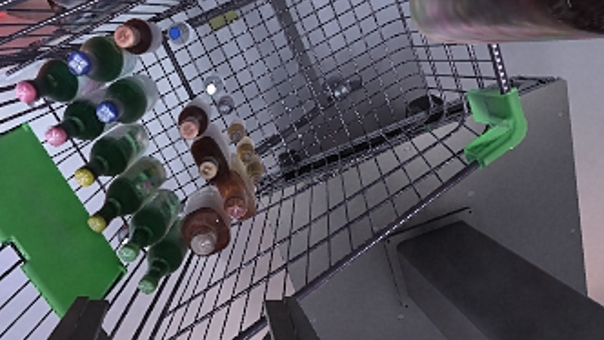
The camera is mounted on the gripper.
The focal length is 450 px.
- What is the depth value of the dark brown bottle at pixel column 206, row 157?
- 656 mm
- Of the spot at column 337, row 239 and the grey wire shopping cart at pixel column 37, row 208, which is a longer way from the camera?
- The spot at column 337, row 239
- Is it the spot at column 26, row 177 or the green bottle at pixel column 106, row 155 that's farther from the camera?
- The green bottle at pixel column 106, row 155
